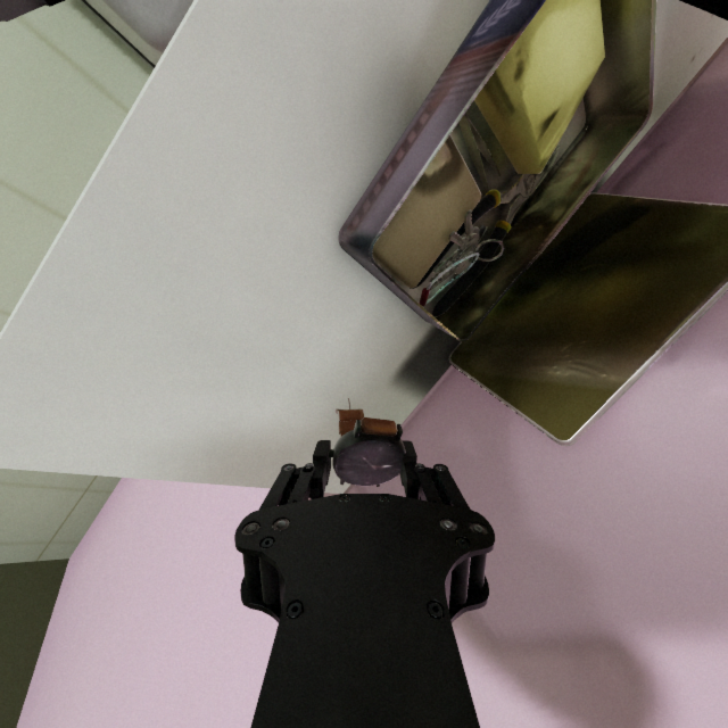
Could you estimate how far the brown strap watch @ (360, 455) is from the camera? (in inches) A rough figure will do.
Answer: 6
How far apart are the brown strap watch @ (360, 455) and the spot at pixel (537, 217) in real space, point to point? (in inches) A rough figure will do.
Answer: 10
The spot at pixel (553, 35) and the spot at pixel (537, 217): which is further from the camera?
Answer: spot at pixel (537, 217)
